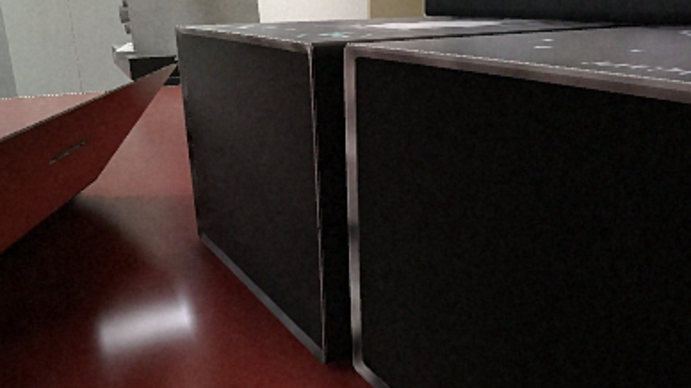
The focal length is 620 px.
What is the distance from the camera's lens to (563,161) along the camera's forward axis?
0.262 feet

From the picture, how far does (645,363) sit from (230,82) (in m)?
0.130

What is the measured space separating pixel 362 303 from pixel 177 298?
7.0 cm

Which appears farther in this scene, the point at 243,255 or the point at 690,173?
the point at 243,255

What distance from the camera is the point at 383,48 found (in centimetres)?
11.0

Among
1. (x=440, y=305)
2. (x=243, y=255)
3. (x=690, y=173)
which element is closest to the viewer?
(x=690, y=173)

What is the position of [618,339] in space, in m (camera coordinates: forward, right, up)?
(0.077, 0.035, -0.018)

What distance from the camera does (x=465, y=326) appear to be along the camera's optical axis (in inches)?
4.14

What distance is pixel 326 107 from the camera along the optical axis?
12.9 cm

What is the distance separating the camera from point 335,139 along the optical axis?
0.131m

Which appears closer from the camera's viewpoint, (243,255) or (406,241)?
(406,241)

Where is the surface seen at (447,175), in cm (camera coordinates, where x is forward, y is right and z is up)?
(10.2, 1.7, 0.3)

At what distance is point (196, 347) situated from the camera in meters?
0.158

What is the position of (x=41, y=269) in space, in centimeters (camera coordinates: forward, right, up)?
(20.8, -9.8, -2.5)

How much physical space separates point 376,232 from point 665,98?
7.0 centimetres

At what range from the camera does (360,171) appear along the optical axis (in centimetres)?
12.8

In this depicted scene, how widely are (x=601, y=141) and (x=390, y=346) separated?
0.071 metres

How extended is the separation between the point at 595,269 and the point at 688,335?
0.014m

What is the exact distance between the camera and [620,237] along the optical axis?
74 mm

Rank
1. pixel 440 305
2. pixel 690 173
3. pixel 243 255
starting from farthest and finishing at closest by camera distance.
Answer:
pixel 243 255, pixel 440 305, pixel 690 173

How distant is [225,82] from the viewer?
6.95 inches
